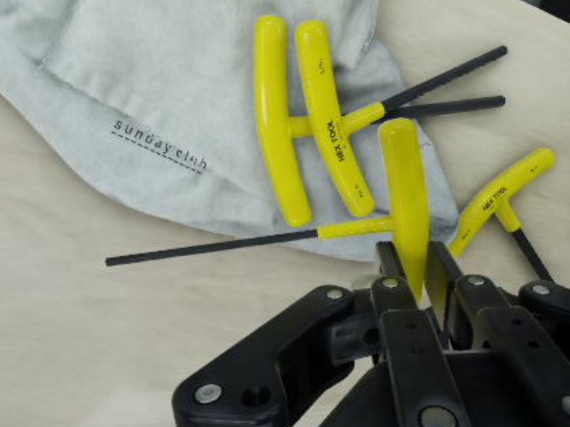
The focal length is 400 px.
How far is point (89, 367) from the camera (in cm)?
28.4
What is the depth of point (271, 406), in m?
0.08
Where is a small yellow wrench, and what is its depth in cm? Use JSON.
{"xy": [395, 155], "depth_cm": 14.5}
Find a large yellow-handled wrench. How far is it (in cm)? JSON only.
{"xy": [526, 169], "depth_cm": 34.4}
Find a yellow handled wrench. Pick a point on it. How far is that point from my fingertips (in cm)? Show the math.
Where the fingertips would meet: pixel (406, 261), depth ≈ 17.1 cm
Yellow handled wrench: pixel (274, 144), depth ≈ 25.6 cm
Forward = object depth - fingertip depth = 25.6 - 17.1 = 8.5 cm
Right of the fingertips ≈ -7.1 cm
Down from the fingertips ≈ -7.0 cm
Straight-line distance = √(forward² + right² + down²) = √(8.5² + (-7.1)² + (-7.0)²) = 13.1 cm
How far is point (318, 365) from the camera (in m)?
0.12
